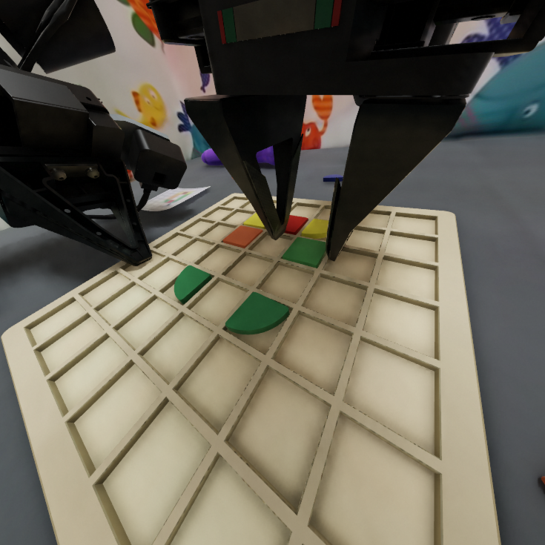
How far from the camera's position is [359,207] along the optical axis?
0.064 meters

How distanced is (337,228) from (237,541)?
0.348 feet

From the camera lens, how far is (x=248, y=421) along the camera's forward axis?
61mm

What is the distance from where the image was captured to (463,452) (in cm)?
4.5

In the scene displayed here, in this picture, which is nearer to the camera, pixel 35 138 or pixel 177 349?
pixel 177 349

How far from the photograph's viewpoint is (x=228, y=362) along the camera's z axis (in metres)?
0.077

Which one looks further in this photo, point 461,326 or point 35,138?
point 35,138

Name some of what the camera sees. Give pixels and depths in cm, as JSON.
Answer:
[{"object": "green quarter round tile", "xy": [185, 288], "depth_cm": 11.0}, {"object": "orange square tile", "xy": [247, 237], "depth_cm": 14.2}, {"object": "pattern card", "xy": [167, 201], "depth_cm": 26.4}, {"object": "green square tile", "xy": [301, 250], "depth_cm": 11.9}]

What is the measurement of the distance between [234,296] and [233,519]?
80mm

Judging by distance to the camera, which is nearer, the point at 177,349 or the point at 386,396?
the point at 386,396

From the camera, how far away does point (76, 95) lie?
11.2 centimetres

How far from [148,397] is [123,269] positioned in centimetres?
11.6

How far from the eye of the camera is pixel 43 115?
10.1cm

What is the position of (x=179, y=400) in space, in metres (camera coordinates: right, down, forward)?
(-0.036, 0.050, 0.066)

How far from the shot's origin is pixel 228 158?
0.081 meters

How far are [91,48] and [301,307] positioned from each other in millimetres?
261

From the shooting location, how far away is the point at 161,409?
0.067 meters

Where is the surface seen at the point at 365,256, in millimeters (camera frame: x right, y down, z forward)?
(62, -10, 112)
